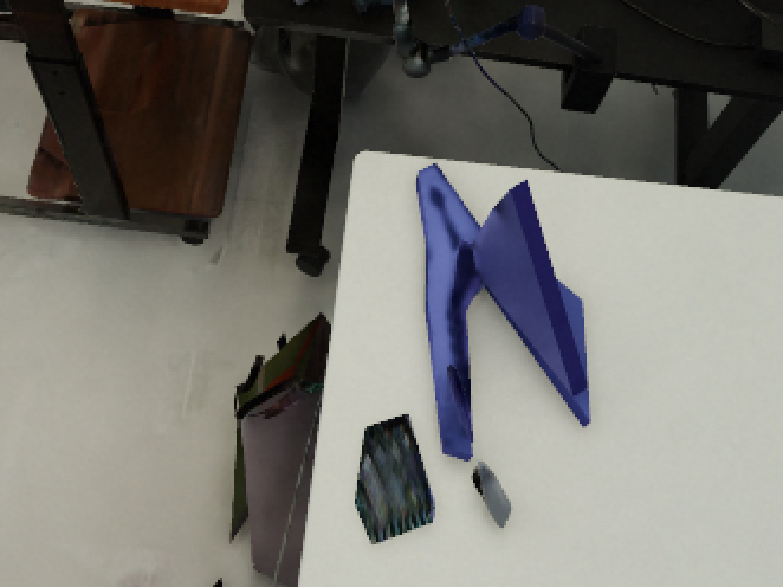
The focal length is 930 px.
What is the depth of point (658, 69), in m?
1.25
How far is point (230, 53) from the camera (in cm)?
203.5
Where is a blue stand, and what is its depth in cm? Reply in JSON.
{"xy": [505, 266], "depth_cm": 93.9}
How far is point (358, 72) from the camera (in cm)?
195.6
